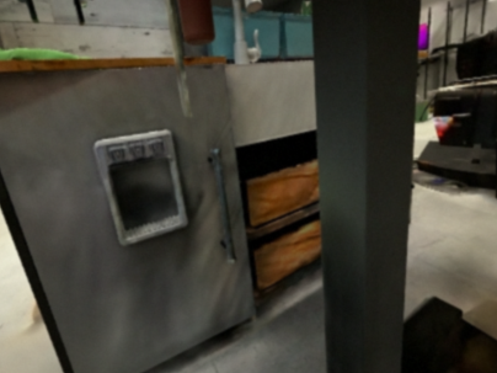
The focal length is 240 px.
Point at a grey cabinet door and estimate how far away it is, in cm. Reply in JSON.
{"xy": [143, 299], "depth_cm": 41.1}
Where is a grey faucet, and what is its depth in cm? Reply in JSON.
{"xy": [251, 1], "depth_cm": 54.3}
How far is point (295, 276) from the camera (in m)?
0.624
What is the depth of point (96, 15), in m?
0.527
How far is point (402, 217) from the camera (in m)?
0.236
